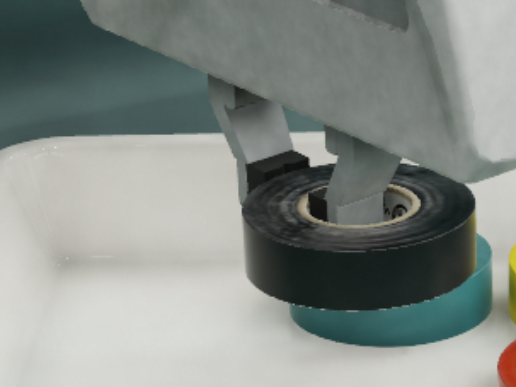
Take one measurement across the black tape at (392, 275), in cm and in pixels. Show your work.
Actual size ≈ 6.9 cm
Opposite edges: (243, 237), (476, 237)
Size in pixels = 476 - 243 = 233 px
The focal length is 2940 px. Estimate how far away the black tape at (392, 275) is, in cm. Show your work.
Depth = focal length · actual size / size in pixels = 2940 · 6.9 / 233 = 87.1 cm
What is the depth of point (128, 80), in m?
1.138
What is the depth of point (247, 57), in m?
0.879
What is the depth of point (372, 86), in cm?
83.4
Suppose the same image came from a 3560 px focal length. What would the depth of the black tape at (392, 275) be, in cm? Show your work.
Depth = focal length · actual size / size in pixels = 3560 · 6.9 / 233 = 105.4 cm
